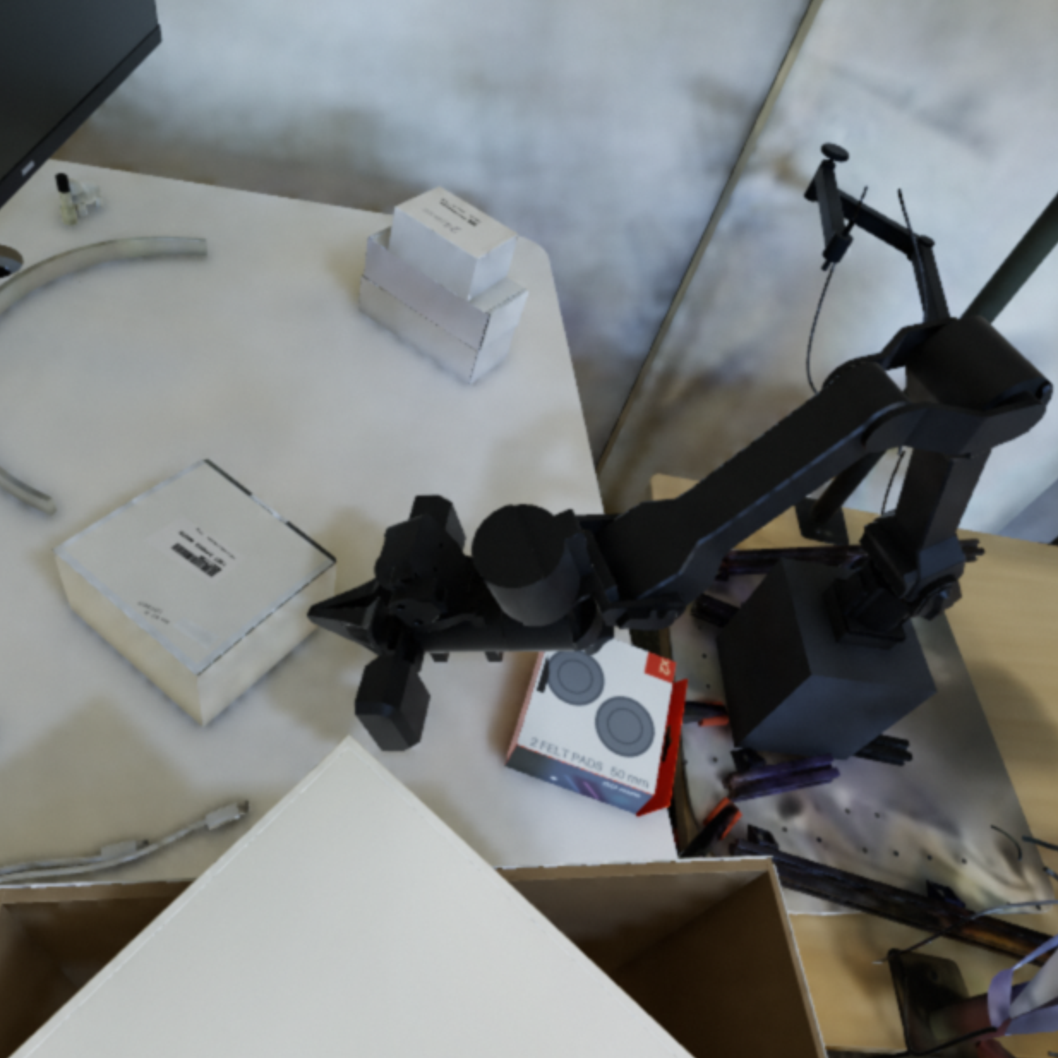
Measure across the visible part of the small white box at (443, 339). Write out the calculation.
Physical size ~ 18.3 cm
Endpoints: (358, 308), (502, 361)
Size in pixels = sqrt((502 - 358)**2 + (361 - 308)**2) = 153 px
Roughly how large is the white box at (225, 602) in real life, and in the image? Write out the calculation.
Physical size ~ 16.8 cm
Endpoints: (119, 507), (284, 656)
Size in pixels = sqrt((284 - 119)**2 + (656 - 507)**2) = 222 px
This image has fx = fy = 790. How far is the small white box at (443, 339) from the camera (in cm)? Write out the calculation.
Depth = focal length * physical size / size in pixels = 790 * 18.3 / 153 = 94.5 cm
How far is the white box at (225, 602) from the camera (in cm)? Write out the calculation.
Depth = focal length * physical size / size in pixels = 790 * 16.8 / 222 = 59.8 cm
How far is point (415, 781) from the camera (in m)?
0.60
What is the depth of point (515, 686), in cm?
67.4
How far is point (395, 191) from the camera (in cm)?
128.4
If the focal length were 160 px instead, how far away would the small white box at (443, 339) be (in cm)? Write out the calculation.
Depth = focal length * physical size / size in pixels = 160 * 18.3 / 153 = 19.1 cm
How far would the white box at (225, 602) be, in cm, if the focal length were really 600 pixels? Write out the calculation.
Depth = focal length * physical size / size in pixels = 600 * 16.8 / 222 = 45.4 cm
